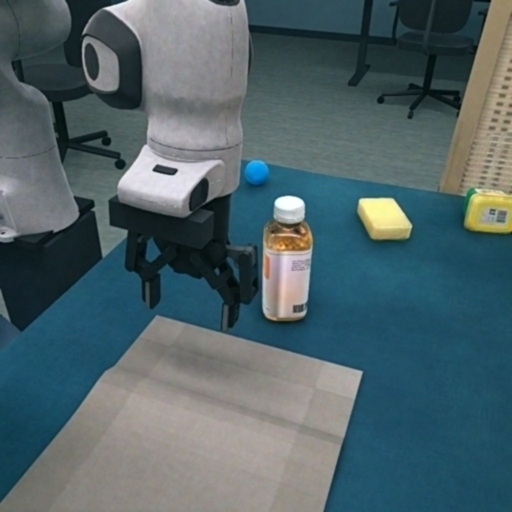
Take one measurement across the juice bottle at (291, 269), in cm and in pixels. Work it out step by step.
Physical span ≈ 6.3 cm
Edges: (263, 269), (310, 270)
Apparent span = sqrt((310 - 263)^2 + (270 - 269)^2) = 47 px
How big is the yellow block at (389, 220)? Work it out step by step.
Physical span ≈ 8.9 cm
Edges: (360, 220), (407, 220)
Apparent span = 407 - 360 = 47 px
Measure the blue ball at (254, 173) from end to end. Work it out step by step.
Physical span ≈ 4.9 cm
Edges: (248, 180), (265, 164)
Apparent span = sqrt((265 - 248)^2 + (180 - 164)^2) = 23 px
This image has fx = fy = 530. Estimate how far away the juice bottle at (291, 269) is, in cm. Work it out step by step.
Distance from the camera = focal length * physical span / apparent span = 530 * 6.3 / 47 = 71.0 cm
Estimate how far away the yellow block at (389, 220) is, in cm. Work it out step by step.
Distance from the camera = focal length * physical span / apparent span = 530 * 8.9 / 47 = 100.4 cm
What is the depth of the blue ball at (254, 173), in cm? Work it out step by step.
Distance from the camera = focal length * physical span / apparent span = 530 * 4.9 / 23 = 112.9 cm
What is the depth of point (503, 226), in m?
0.971
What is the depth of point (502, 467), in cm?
56.7
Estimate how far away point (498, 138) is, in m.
1.061
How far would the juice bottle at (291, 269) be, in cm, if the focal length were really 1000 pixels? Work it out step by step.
Distance from the camera = focal length * physical span / apparent span = 1000 * 6.3 / 47 = 134.0 cm
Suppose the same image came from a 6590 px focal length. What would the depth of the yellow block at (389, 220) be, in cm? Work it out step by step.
Distance from the camera = focal length * physical span / apparent span = 6590 * 8.9 / 47 = 1247.9 cm
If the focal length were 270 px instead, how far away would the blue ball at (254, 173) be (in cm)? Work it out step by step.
Distance from the camera = focal length * physical span / apparent span = 270 * 4.9 / 23 = 57.5 cm
